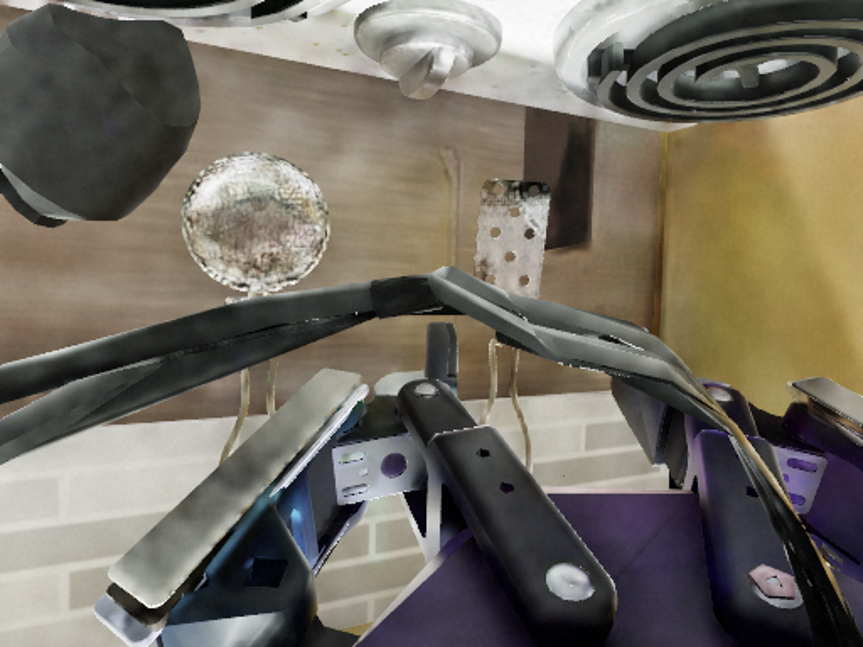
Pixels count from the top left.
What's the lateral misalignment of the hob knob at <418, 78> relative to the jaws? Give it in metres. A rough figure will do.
Left 0.03 metres
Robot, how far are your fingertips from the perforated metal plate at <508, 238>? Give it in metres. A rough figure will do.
0.07 metres
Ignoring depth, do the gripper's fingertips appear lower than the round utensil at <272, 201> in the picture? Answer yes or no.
Yes
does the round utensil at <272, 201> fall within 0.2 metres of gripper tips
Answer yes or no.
Yes
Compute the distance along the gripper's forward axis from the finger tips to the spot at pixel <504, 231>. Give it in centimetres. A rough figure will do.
7 centimetres
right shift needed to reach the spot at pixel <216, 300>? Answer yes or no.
No
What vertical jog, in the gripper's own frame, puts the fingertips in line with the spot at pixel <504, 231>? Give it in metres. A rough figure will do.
Up 0.02 metres
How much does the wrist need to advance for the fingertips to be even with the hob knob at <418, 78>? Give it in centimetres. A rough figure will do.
8 centimetres
